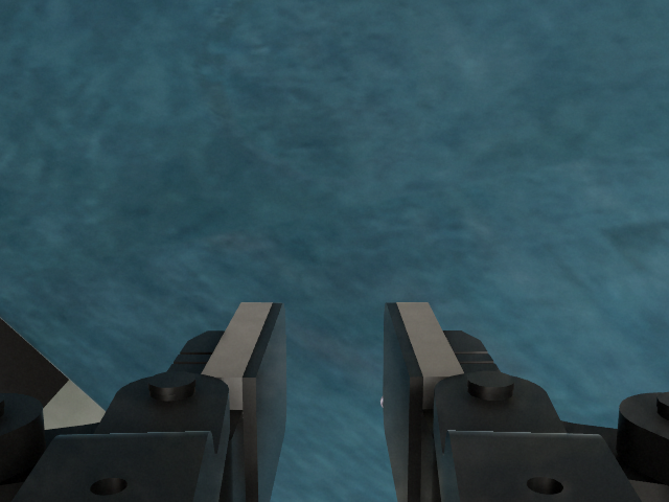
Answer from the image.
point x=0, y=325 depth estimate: 520 mm
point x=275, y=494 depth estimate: 302 mm
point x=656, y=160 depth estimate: 277 mm
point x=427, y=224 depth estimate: 281 mm
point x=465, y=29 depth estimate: 268 mm
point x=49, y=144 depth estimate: 275 mm
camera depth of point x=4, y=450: 75 mm
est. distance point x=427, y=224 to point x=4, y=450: 218 mm
